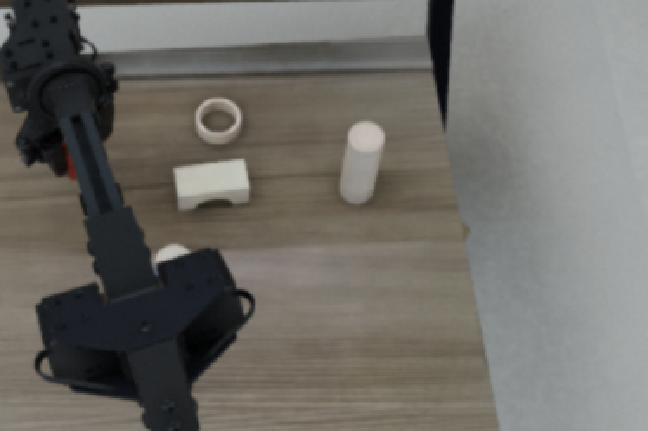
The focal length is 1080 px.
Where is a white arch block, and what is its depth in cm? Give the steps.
Pixel: (219, 184)
Opposite edges: (177, 189), (247, 180)
Size in pixels = √((247 − 177)² + (189 − 180)²) = 71 px
Real size ≈ 6.0 cm
Distance from the camera = focal length × real size / size in pixels = 1080 × 6.0 / 71 = 91.3 cm
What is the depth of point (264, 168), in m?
0.956
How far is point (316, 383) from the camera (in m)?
0.862
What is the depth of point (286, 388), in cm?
85.9
